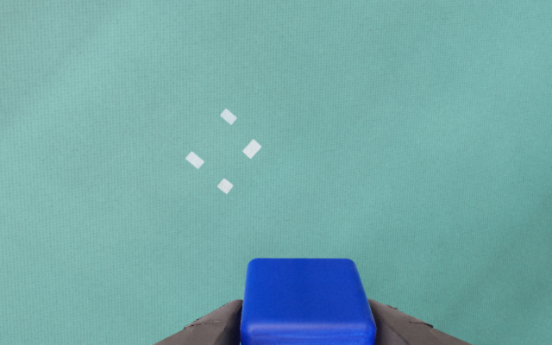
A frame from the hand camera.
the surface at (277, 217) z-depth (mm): 246
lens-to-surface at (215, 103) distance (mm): 230
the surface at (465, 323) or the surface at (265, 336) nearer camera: surface at (265, 336)
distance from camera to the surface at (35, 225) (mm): 219
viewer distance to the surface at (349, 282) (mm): 151
